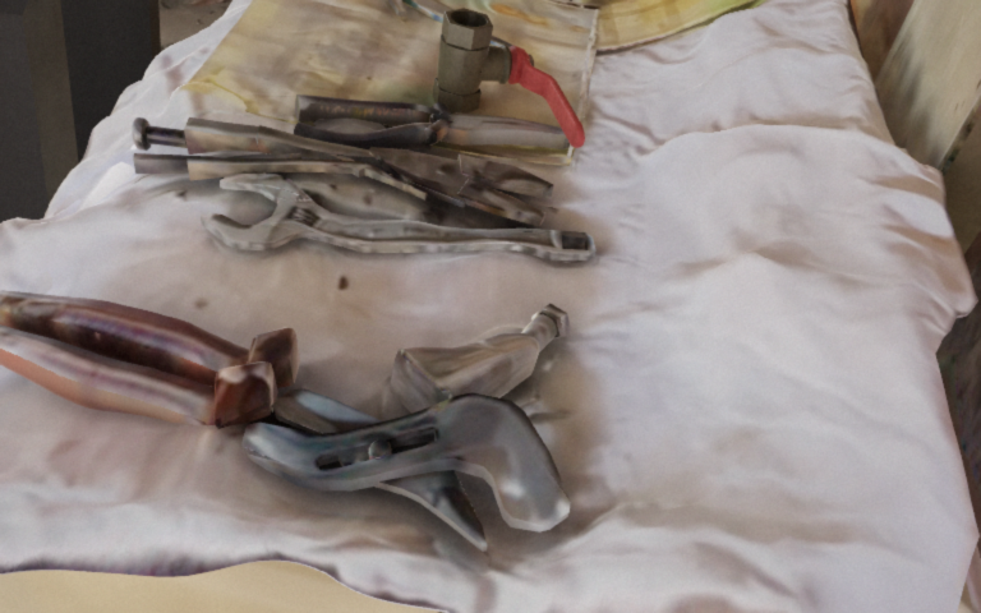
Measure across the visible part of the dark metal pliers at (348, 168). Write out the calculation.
Actual size ≈ 21.7 cm
Endpoints: (133, 140), (551, 195)
Size in pixels = √((551 - 133)² + (195 - 140)²) = 422 px
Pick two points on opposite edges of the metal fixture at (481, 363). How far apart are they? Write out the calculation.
Actual size ≈ 7.2 cm
Endpoints: (389, 390), (547, 344)
Size in pixels = √((547 - 389)² + (390 - 344)²) = 165 px
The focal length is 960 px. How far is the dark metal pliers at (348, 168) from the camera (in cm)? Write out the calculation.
Depth = focal length × actual size / size in pixels = 960 × 21.7 / 422 = 49.4 cm
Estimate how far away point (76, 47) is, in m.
1.563
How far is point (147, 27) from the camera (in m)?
1.559
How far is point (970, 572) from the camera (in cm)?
33.2
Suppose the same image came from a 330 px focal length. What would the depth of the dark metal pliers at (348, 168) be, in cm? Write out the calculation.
Depth = focal length × actual size / size in pixels = 330 × 21.7 / 422 = 17.0 cm
